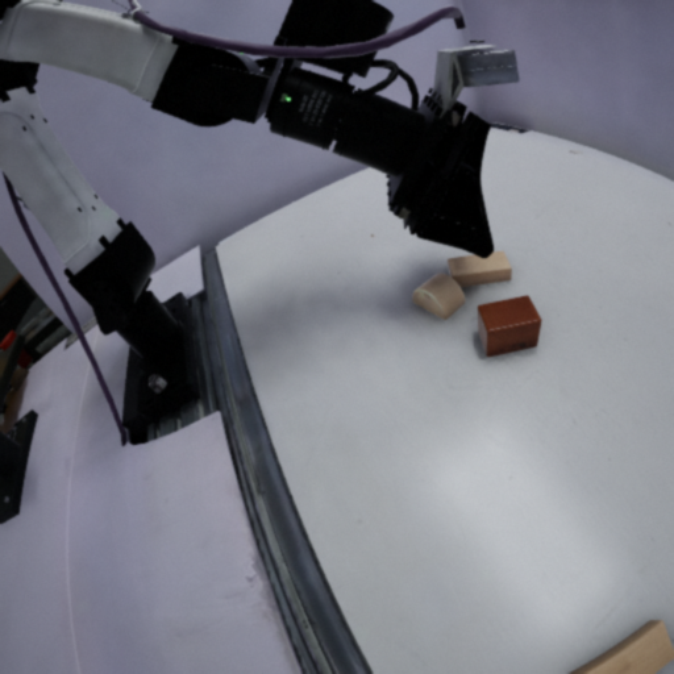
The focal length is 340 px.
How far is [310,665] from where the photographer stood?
0.484 ft

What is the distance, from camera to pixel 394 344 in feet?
0.976

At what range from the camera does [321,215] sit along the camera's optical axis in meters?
0.527

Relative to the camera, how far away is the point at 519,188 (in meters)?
0.415

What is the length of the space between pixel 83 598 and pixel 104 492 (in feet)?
0.390

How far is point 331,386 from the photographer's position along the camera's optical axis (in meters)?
0.288

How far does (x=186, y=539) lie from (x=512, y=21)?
95.6 cm

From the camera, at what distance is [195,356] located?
39.6cm

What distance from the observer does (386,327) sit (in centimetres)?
31.5

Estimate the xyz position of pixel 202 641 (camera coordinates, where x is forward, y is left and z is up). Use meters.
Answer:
(0.158, 0.095, -0.215)

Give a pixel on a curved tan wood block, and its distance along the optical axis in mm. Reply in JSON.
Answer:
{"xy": [452, 296], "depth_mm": 291}

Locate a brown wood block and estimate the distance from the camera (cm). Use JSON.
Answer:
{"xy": [494, 319], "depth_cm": 23.9}

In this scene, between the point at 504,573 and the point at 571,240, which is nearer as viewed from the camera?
the point at 504,573

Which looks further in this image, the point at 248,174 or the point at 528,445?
the point at 248,174

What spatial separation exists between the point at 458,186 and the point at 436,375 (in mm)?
148

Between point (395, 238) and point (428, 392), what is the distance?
23.0cm

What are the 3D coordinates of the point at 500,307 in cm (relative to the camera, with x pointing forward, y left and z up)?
(24.4, -12.8, 2.3)

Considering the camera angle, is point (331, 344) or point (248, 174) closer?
point (331, 344)

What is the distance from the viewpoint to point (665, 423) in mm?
159
